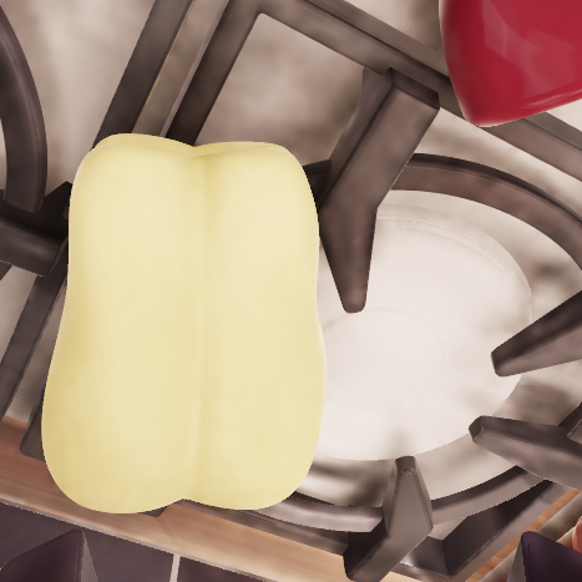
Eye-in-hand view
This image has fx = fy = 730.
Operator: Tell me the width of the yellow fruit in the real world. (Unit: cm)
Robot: 4.0
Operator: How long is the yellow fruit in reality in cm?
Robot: 5.8
